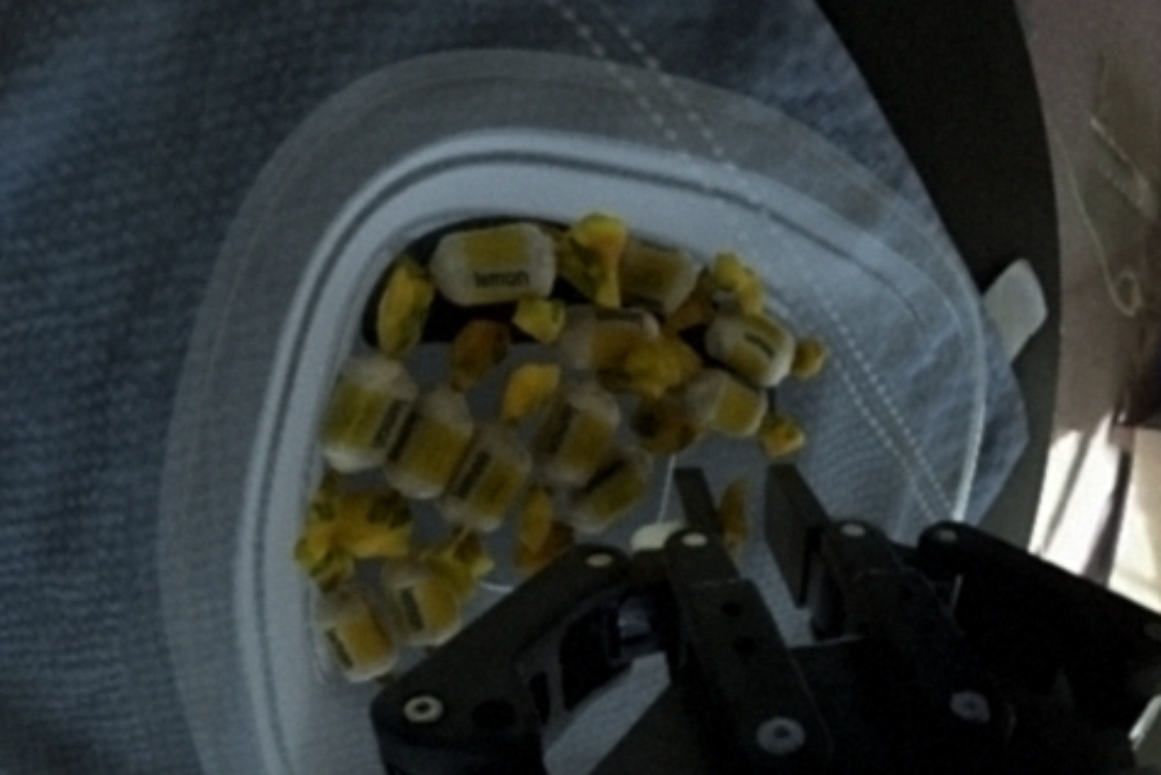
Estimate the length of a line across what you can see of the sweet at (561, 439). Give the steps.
Actual size ≈ 1.6 cm
Opposite edges: (540, 422), (596, 467)
Size in pixels = sqrt((596 - 540)^2 + (467 - 422)^2) = 72 px
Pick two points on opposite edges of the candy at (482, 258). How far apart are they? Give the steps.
Actual size ≈ 4.7 cm
Opposite edges: (396, 257), (618, 260)
Size in pixels = sqrt((618 - 396)^2 + (260 - 257)^2) = 222 px
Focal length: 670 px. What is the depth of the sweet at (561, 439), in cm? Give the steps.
Distance from the camera = focal length * actual size / size in pixels = 670 * 1.6 / 72 = 14.9 cm
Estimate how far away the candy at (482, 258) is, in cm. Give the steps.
Distance from the camera = focal length * actual size / size in pixels = 670 * 4.7 / 222 = 14.2 cm
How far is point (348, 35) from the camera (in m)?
0.12
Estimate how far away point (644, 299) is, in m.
0.15
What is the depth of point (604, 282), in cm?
14.1
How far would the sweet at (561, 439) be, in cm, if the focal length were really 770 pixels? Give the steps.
Distance from the camera = focal length * actual size / size in pixels = 770 * 1.6 / 72 = 17.1 cm
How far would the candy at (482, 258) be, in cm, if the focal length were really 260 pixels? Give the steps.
Distance from the camera = focal length * actual size / size in pixels = 260 * 4.7 / 222 = 5.5 cm
